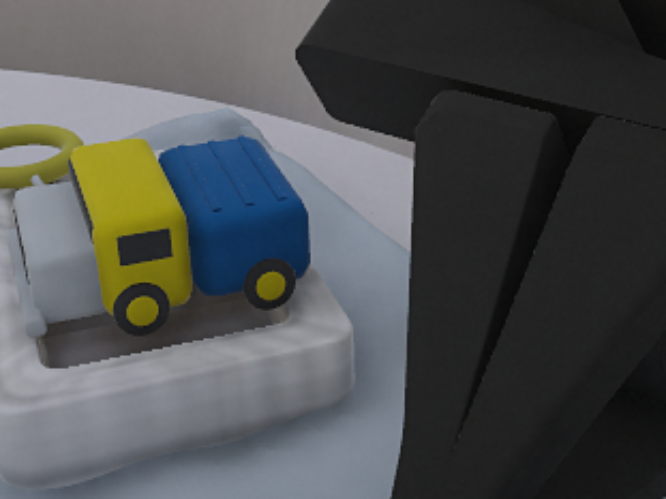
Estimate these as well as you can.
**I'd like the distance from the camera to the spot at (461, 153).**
Roughly 14.9 cm.

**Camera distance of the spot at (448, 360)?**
Roughly 14.4 cm.

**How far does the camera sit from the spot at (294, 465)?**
Roughly 23.5 cm.

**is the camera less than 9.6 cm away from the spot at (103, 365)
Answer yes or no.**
No.

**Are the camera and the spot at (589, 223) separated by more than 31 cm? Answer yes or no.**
No.

